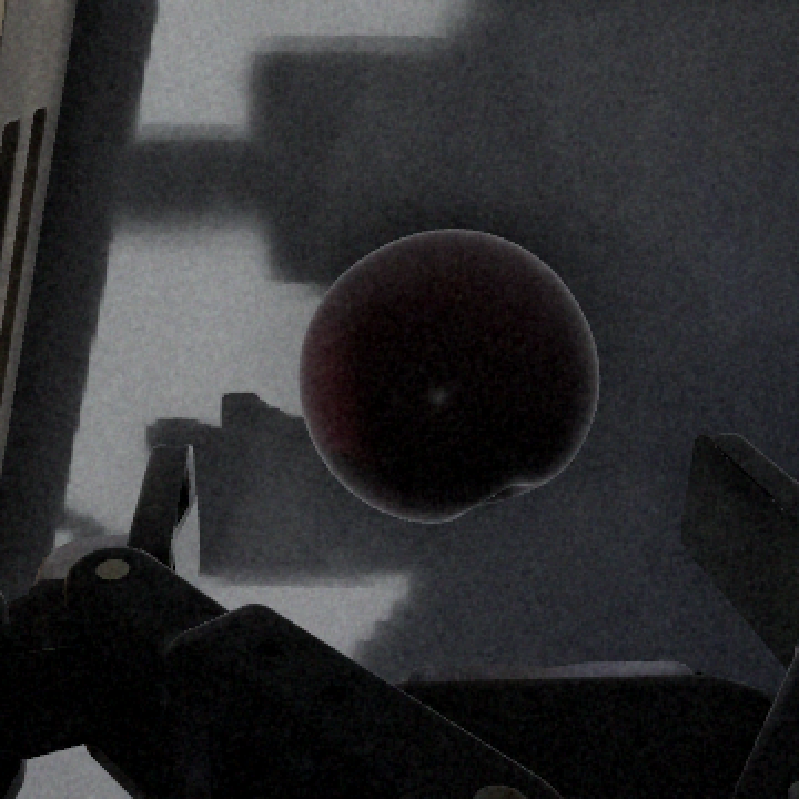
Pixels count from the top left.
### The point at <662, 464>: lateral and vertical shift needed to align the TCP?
0.058 m to the right, 0.017 m down

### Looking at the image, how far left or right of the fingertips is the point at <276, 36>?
0.028 m to the left

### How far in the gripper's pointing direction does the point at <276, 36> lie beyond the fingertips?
about 0.027 m

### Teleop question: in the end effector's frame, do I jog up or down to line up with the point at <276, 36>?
up

